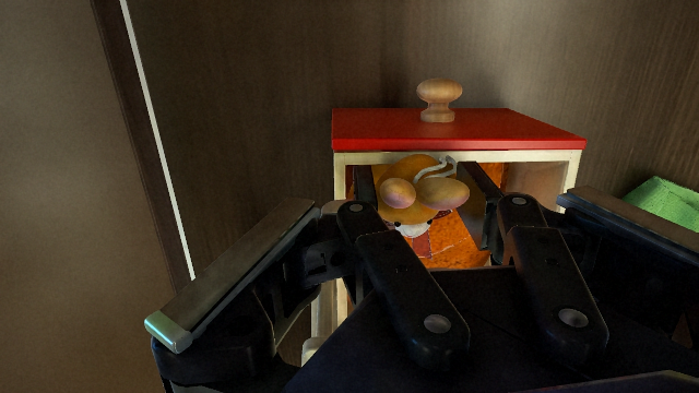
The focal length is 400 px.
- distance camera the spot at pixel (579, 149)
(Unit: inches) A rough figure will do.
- 7 inches
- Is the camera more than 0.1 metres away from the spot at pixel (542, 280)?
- no
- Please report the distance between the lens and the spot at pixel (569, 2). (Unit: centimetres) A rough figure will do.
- 24 centimetres
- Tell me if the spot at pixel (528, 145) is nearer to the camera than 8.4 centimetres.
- no
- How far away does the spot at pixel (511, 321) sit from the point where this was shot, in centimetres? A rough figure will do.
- 8 centimetres
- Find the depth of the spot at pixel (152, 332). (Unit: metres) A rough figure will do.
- 0.08 metres
